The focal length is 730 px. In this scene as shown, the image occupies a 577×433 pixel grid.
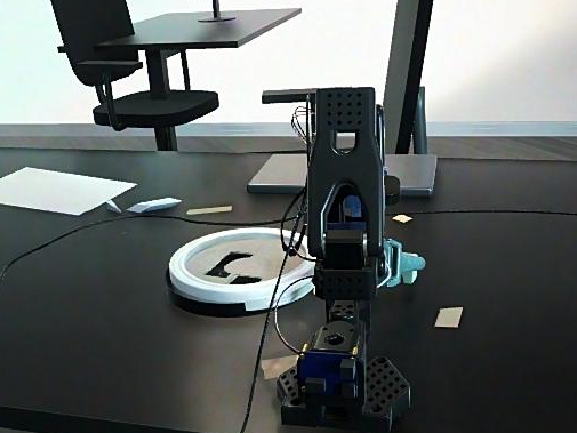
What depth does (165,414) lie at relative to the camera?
0.64 meters

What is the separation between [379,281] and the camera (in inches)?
29.08

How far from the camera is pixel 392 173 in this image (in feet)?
3.83

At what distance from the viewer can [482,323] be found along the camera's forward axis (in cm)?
74.6

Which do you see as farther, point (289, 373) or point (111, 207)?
point (111, 207)

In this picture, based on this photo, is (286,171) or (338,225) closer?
(338,225)

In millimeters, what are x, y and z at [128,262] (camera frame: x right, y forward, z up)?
(-206, 947, -59)

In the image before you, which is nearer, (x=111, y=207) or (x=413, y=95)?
(x=111, y=207)

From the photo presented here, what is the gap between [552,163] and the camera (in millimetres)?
1214

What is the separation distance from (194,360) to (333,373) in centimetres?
22.0

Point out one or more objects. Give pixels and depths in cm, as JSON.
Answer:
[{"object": "paper sheet", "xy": [80, 200], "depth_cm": 118.1}]

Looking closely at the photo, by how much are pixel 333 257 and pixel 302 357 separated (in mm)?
103

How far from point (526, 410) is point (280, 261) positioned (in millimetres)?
348

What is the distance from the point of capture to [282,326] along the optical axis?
76.8 centimetres

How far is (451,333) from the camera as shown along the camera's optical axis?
733 millimetres

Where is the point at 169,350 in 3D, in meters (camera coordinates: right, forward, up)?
(-0.119, 0.737, -0.134)

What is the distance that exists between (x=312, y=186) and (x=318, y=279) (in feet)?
0.25

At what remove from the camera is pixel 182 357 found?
72.4 centimetres
